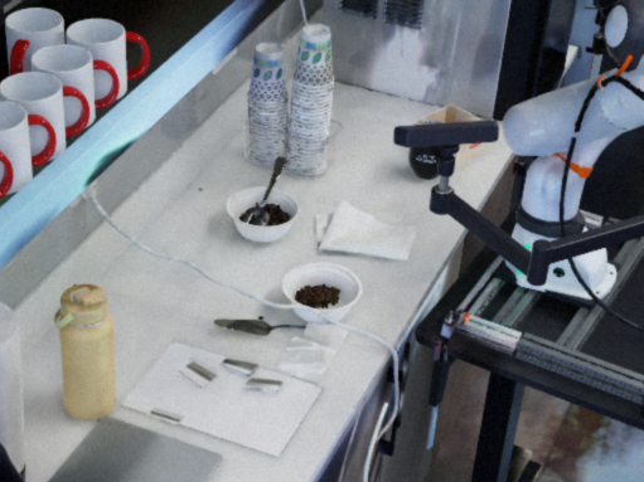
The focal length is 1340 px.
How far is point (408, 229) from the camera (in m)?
2.809
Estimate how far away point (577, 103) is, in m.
2.395
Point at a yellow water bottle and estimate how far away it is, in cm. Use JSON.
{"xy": [82, 398], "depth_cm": 229.7}
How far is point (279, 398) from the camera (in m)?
2.385
